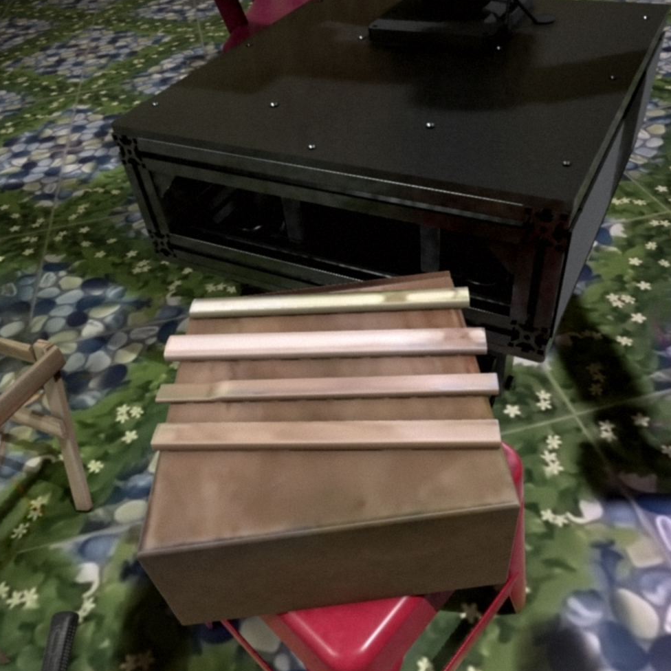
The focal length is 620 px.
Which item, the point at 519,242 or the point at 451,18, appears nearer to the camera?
the point at 519,242

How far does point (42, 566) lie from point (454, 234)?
0.665m

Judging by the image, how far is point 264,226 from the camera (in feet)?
2.726

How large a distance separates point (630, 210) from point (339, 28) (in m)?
0.683

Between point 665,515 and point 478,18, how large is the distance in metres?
0.661

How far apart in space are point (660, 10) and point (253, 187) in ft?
1.908

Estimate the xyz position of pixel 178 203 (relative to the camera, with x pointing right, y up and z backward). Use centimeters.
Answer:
(-19.6, 16.4, -79.1)

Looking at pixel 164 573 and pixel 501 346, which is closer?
pixel 164 573

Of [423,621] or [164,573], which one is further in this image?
[423,621]

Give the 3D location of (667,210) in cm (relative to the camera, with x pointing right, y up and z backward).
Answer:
(64.0, 24.1, -120.0)

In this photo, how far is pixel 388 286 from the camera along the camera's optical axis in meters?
0.530

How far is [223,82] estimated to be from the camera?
0.776 meters

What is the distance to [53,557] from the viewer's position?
2.567 feet

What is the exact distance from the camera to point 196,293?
45.65 inches

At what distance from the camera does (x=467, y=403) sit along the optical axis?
16.76 inches

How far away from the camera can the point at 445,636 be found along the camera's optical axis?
65.8 cm

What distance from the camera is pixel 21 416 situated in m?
0.768
